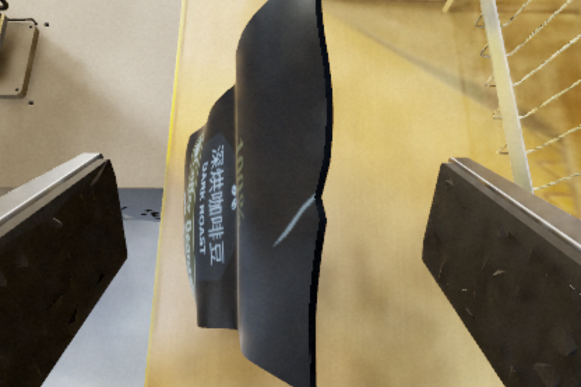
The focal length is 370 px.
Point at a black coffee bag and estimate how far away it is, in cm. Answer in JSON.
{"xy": [235, 271], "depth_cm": 16.2}
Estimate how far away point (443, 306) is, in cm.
28.9
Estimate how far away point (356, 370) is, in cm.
27.6
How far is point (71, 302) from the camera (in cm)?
6.1
